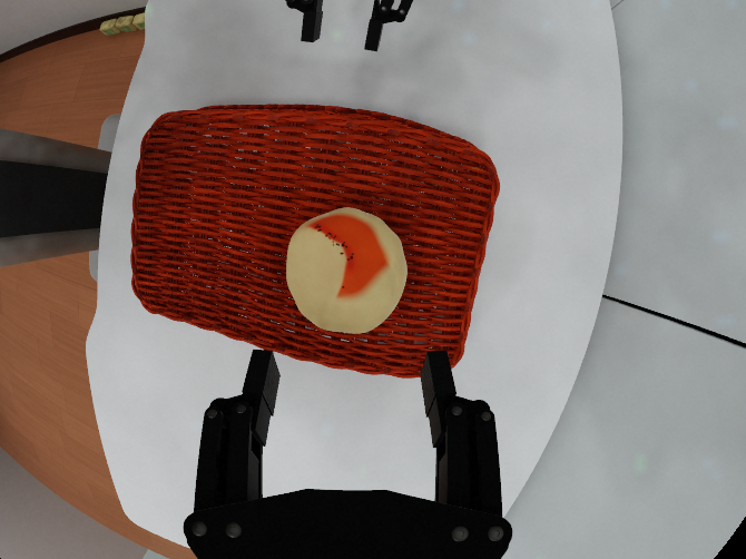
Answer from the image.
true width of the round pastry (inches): 2.2
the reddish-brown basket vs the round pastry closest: round pastry
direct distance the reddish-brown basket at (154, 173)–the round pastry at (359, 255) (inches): 5.9
